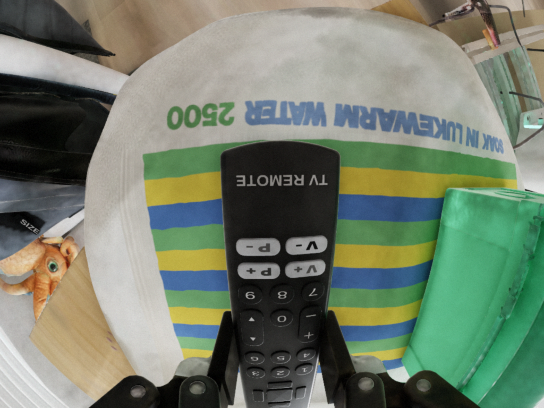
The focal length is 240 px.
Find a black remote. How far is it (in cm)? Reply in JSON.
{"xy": [297, 260], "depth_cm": 7.6}
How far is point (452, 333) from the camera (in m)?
0.09
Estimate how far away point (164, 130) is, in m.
0.10
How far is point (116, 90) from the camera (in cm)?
30.3
